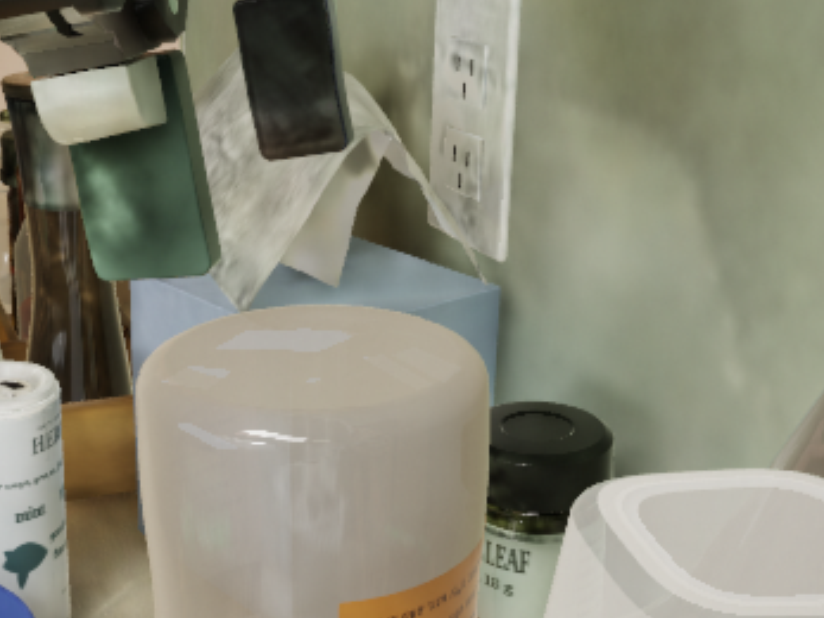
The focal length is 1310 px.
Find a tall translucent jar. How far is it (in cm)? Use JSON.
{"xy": [374, 436], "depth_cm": 25.5}
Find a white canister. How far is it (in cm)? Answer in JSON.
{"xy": [17, 493], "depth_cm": 50.3}
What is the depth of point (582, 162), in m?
0.492
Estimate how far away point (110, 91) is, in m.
0.198
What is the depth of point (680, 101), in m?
0.434
